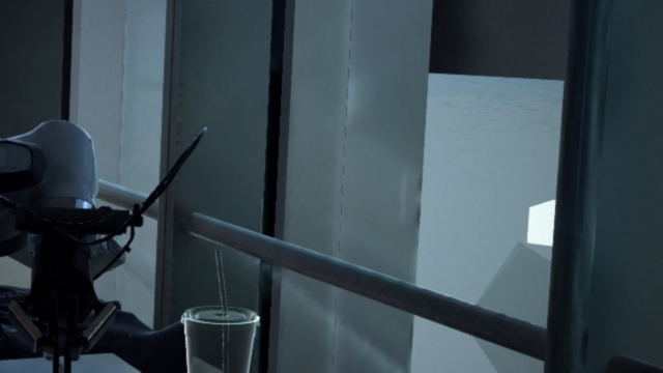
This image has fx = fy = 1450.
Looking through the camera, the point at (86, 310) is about 1.8m away.
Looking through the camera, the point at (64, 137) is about 1.9m away.
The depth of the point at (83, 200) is 1.8m.
